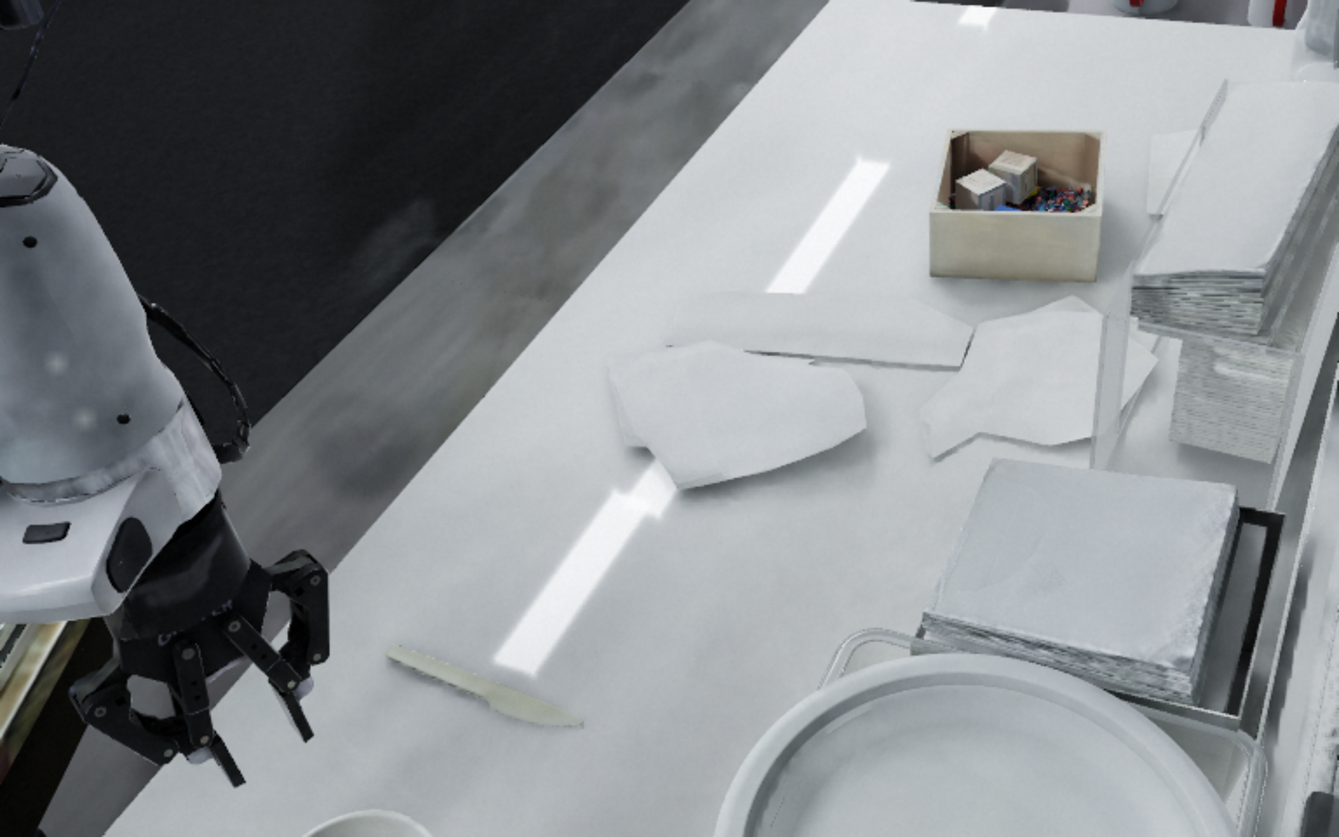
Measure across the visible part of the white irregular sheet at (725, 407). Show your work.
True size ≈ 17.6 cm
Edge pixels: (620, 428), (855, 383)
Size in the image = √((855 − 620)² + (428 − 383)²) = 239 px
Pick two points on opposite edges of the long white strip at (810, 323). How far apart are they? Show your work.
True size ≈ 23.9 cm
Edge pixels: (676, 313), (971, 335)
Size in the image = √((971 − 676)² + (335 − 313)²) = 296 px
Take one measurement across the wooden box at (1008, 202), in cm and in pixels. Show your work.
True size ≈ 13.0 cm
Edge pixels: (931, 200), (1101, 206)
Size in the image = √((1101 − 931)² + (206 − 200)²) = 170 px
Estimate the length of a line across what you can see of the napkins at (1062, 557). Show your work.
True size ≈ 13.2 cm
Edge pixels: (960, 532), (1223, 598)
Size in the image = √((1223 − 960)² + (598 − 532)²) = 271 px
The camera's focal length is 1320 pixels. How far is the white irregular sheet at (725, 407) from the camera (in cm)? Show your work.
Distance = focal length × true size / size in the image = 1320 × 17.6 / 239 = 97.2 cm
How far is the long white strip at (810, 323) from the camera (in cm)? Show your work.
Distance = focal length × true size / size in the image = 1320 × 23.9 / 296 = 106.6 cm
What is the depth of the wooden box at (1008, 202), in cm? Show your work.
Distance = focal length × true size / size in the image = 1320 × 13.0 / 170 = 100.9 cm
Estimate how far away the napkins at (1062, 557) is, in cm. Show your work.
Distance = focal length × true size / size in the image = 1320 × 13.2 / 271 = 64.3 cm
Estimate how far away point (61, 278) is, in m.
0.542
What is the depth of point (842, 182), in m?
1.219
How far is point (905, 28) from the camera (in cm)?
143.7
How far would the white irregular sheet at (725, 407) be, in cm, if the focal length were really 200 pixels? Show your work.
Distance = focal length × true size / size in the image = 200 × 17.6 / 239 = 14.7 cm
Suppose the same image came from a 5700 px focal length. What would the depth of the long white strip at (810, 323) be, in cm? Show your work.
Distance = focal length × true size / size in the image = 5700 × 23.9 / 296 = 460.2 cm
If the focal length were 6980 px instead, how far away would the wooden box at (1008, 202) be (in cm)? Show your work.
Distance = focal length × true size / size in the image = 6980 × 13.0 / 170 = 533.8 cm
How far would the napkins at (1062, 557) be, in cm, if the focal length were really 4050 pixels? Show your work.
Distance = focal length × true size / size in the image = 4050 × 13.2 / 271 = 197.3 cm
